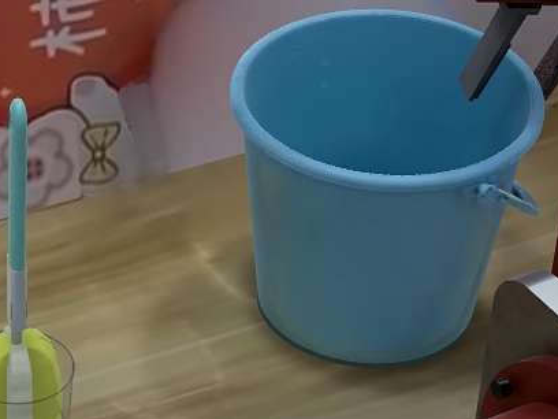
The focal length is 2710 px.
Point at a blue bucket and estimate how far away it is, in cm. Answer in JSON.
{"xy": [383, 282], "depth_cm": 179.0}
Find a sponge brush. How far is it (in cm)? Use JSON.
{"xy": [6, 358], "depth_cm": 170.2}
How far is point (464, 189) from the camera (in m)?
1.740
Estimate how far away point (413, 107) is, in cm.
189.5
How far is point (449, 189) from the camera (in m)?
1.734
